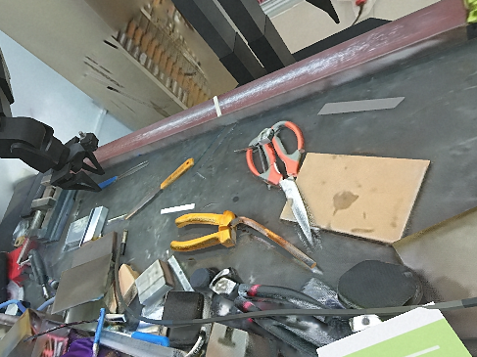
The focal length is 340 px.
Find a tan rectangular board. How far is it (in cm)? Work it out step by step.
Position in the image: (385, 185)
Edge pixels: (300, 195), (415, 202)
Size in the image = √((415 − 300)² + (202 − 195)²) = 115 px
Physical size ≈ 12.9 cm
Distance = focal length × physical size ÷ size in the image = 340 × 12.9 ÷ 115 = 38.1 cm
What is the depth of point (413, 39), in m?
0.408
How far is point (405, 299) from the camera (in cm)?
30.6
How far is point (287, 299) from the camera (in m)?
0.384
